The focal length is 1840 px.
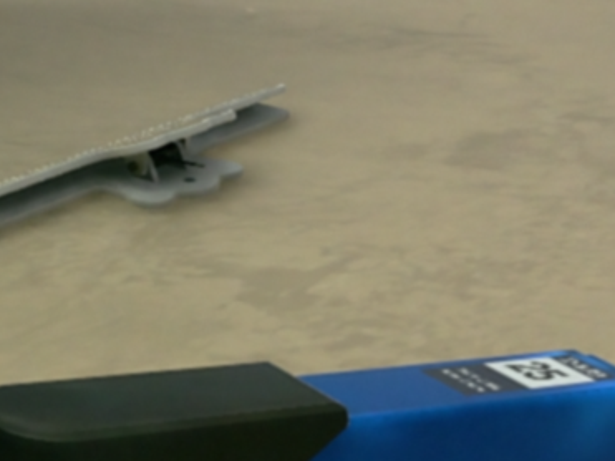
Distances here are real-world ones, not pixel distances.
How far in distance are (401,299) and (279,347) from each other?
4.4 cm

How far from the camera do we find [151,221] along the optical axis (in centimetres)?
54.4

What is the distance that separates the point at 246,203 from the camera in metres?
0.559

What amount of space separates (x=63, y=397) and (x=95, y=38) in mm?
443

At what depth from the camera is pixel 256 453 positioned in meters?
0.302

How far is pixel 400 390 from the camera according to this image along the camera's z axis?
334 millimetres

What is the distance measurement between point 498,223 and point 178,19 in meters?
0.249

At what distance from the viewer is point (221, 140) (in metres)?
0.605

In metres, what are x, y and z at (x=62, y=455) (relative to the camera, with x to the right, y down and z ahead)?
(-0.036, 0.034, 0.279)

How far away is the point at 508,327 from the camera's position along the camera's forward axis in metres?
0.475

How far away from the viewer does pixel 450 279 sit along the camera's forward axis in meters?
0.504

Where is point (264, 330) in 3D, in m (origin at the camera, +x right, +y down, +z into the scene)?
(-0.011, 0.026, 0.473)

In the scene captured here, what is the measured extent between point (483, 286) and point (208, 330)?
0.257 feet

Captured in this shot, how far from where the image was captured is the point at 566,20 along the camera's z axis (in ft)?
2.489

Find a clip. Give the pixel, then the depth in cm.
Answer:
(140, 164), 56.4 cm
